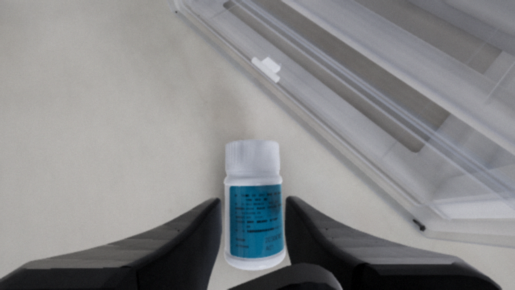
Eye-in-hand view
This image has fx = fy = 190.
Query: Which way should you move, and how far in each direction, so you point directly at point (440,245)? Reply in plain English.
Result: Approximately 0.136 m right and 0.042 m down.
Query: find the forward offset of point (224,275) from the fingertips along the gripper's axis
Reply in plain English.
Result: 0.023 m in the pointing direction.
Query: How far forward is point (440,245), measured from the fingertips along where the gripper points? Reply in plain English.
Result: About 0.031 m along the axis.
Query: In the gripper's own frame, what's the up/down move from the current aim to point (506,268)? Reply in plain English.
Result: 0.055 m down in the wrist view.
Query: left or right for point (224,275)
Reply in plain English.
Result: It's left for point (224,275).
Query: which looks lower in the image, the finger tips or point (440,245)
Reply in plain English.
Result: Point (440,245) is lower in the image.
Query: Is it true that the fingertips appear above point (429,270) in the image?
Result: Yes.
